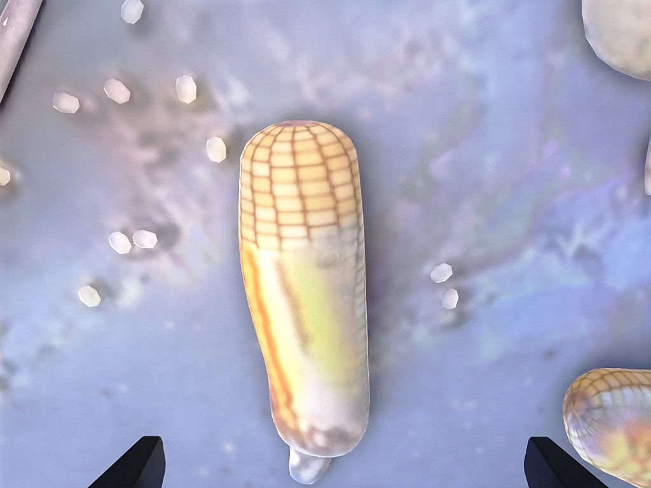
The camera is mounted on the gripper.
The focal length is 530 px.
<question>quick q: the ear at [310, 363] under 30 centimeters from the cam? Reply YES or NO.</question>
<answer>YES</answer>
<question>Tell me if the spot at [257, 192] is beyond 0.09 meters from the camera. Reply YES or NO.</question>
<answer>YES</answer>
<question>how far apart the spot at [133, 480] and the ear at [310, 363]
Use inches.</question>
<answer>3.4 inches</answer>
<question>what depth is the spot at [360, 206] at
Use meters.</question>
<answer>0.178 meters</answer>
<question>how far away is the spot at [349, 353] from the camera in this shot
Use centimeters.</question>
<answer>18.8 centimeters</answer>
